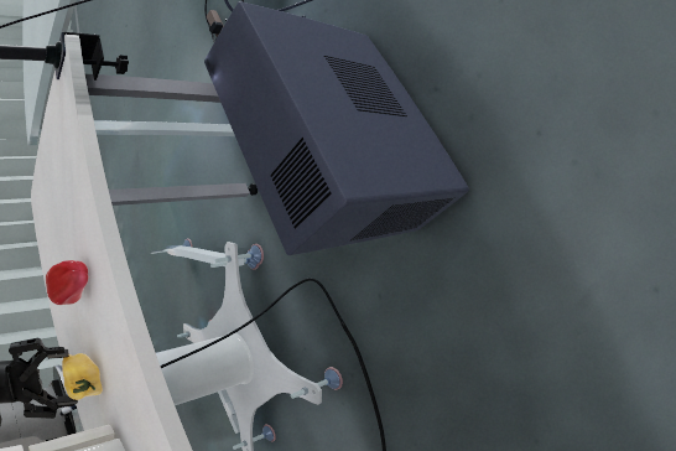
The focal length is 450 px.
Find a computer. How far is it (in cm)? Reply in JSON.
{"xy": [336, 160], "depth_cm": 73.1}
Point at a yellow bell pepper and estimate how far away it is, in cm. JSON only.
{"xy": [74, 372], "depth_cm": 62.5}
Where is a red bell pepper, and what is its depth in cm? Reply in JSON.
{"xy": [73, 274], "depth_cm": 61.4}
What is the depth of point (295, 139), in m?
0.77
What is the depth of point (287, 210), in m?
0.79
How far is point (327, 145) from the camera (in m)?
0.74
